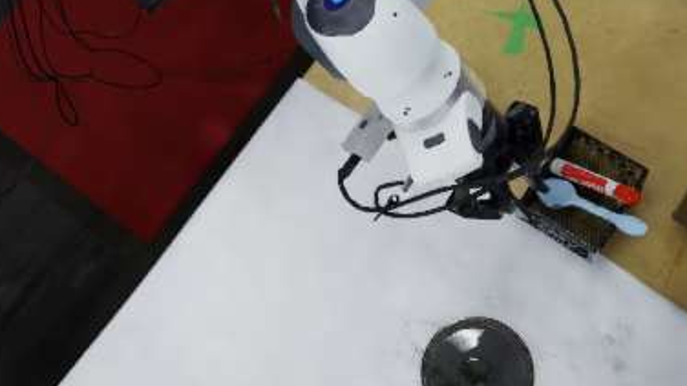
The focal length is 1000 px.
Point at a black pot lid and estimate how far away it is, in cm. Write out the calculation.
Position in the image: (454, 375)
Edges: (420, 374), (534, 374)
Apparent span = 534 − 420 = 114 px
Physical span ≈ 12.3 cm
Depth = focal length × physical span / apparent span = 1000 × 12.3 / 114 = 107.9 cm
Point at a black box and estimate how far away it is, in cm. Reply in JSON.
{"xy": [527, 194], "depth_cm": 111.0}
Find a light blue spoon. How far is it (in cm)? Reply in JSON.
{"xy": [558, 194], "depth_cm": 112.8}
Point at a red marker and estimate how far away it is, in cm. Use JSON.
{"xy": [600, 183], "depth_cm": 108.0}
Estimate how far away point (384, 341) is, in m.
1.130
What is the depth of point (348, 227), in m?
1.178
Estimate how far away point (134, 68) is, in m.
2.120
